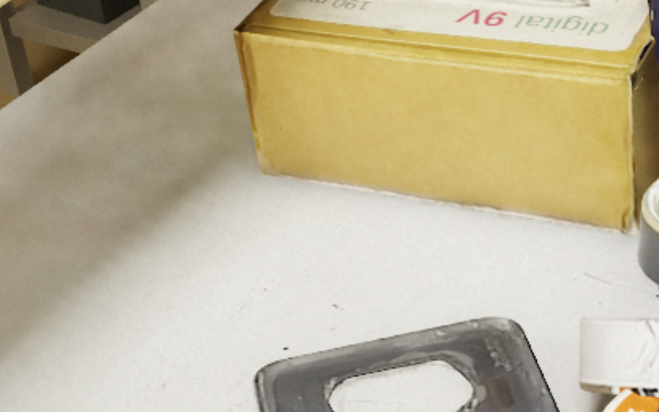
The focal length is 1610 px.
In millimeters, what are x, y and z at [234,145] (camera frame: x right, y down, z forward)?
(-33, -21, 566)

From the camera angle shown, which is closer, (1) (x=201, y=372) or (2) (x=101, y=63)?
(1) (x=201, y=372)

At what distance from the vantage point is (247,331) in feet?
1.570

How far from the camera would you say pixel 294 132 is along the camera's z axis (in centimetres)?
52.9

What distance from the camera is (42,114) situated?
60.0 centimetres

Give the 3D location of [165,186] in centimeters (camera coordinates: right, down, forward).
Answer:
(-5.6, -0.7, 54.9)

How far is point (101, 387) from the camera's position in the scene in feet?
1.527

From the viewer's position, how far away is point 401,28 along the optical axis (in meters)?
0.503

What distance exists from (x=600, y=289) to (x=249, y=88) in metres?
0.134

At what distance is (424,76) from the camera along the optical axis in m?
0.492

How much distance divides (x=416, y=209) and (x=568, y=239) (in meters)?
0.052

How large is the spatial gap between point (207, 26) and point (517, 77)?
0.198m

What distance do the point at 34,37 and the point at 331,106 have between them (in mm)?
1583

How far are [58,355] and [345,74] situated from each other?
0.406 feet

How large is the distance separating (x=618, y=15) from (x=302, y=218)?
120 mm

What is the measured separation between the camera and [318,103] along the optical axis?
0.517 meters

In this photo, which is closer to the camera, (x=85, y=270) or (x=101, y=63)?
(x=85, y=270)

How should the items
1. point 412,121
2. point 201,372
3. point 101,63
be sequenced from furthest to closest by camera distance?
point 101,63 > point 412,121 > point 201,372

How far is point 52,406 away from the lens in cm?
46.1

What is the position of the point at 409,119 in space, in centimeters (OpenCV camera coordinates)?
(2.5, -2.7, 50.4)

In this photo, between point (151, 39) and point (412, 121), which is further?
point (151, 39)

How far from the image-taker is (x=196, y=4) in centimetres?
66.0

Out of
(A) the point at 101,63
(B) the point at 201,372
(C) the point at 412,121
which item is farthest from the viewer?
(A) the point at 101,63
